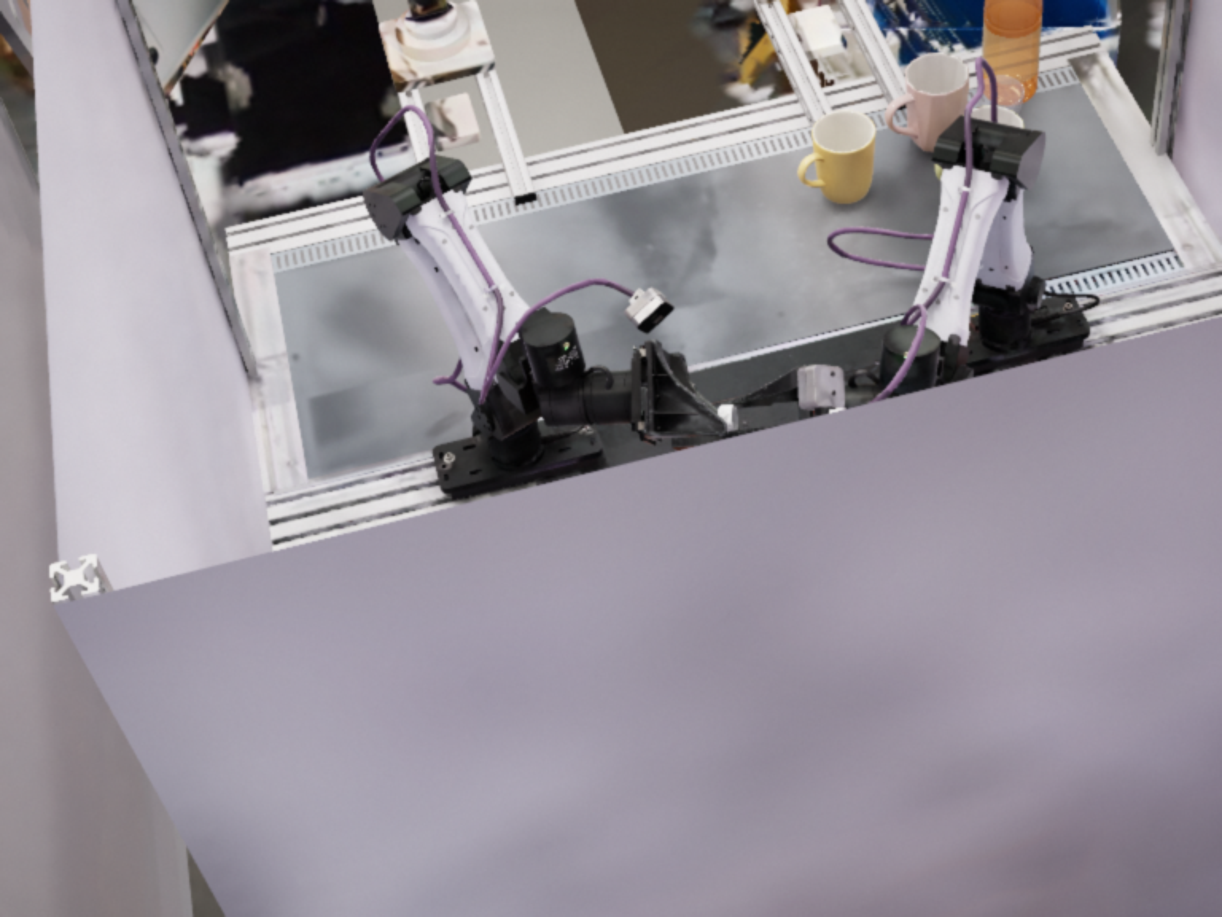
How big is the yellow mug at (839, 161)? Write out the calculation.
True span ~ 11.7 cm
Edge pixels: (827, 197), (857, 111)
Span in pixels = sqrt((857 - 827)**2 + (197 - 111)**2) = 91 px
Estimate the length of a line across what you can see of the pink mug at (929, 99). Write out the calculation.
True span ~ 12.0 cm
Edge pixels: (911, 139), (951, 55)
Span in pixels = sqrt((951 - 911)**2 + (139 - 55)**2) = 93 px
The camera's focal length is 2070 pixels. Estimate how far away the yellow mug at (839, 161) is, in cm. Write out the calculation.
Distance from the camera = focal length * true span / span in pixels = 2070 * 11.7 / 91 = 266.1 cm
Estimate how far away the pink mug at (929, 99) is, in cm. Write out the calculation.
Distance from the camera = focal length * true span / span in pixels = 2070 * 12.0 / 93 = 267.1 cm
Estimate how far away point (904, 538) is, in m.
1.426
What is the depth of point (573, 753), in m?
1.537
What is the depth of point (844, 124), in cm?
270.7
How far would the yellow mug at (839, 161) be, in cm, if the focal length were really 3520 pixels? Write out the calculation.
Distance from the camera = focal length * true span / span in pixels = 3520 * 11.7 / 91 = 452.6 cm
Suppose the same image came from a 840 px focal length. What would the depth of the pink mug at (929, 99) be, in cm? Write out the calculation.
Distance from the camera = focal length * true span / span in pixels = 840 * 12.0 / 93 = 108.4 cm
